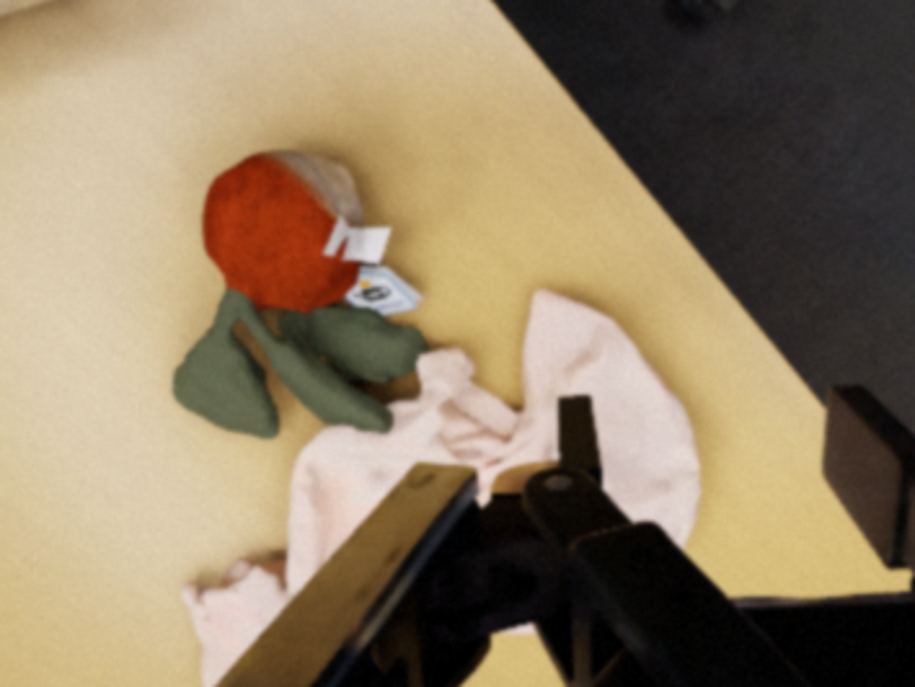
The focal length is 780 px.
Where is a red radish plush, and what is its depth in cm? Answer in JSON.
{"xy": [311, 231], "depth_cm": 36.4}
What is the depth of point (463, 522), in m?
0.113
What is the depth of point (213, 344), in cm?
40.7
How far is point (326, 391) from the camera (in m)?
0.424
